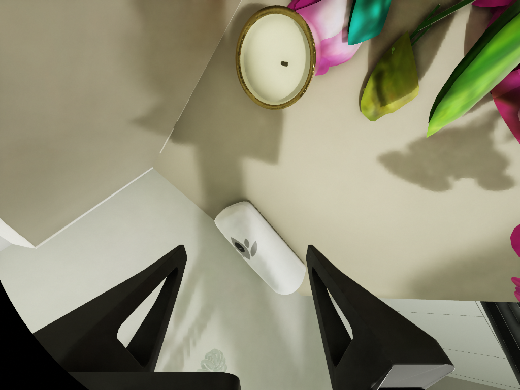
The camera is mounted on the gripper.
Q: How far should the jaws open to grab the white air freshener @ (254, 229)? Roughly is fine.
A: 7 centimetres
Q: How wide do my fingers need to spread to hold the gold candle @ (276, 67)? Roughly is fine.
A: 5 centimetres
Q: How far from the camera would you say the gold candle @ (276, 67) is? Roughly is fine.
A: 12 centimetres
